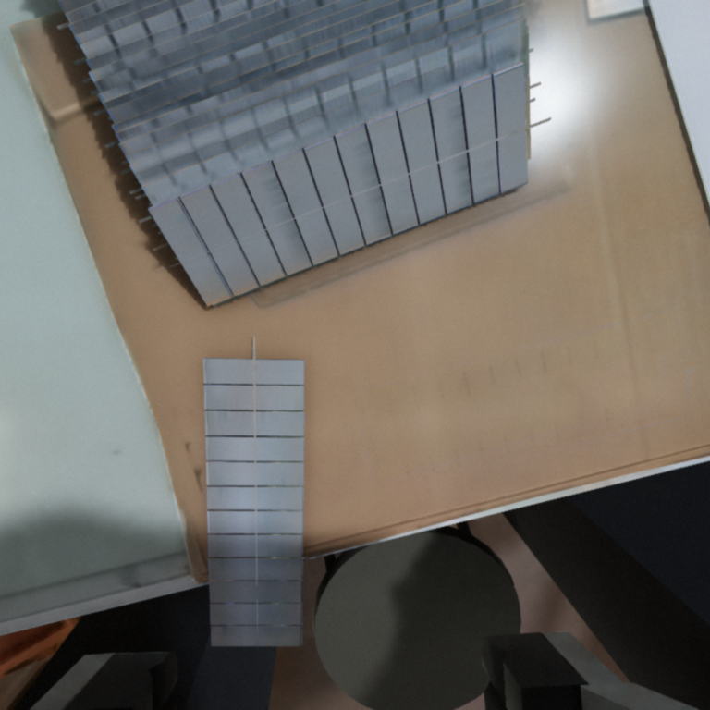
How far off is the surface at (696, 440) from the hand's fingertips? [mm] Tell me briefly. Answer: 187 mm.
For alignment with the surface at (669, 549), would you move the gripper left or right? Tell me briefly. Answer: right
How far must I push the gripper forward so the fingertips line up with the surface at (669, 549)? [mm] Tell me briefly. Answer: Roughly 239 mm.
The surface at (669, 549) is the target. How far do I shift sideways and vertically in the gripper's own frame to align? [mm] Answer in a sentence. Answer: The gripper should go 240 mm to the right and 52 mm down.
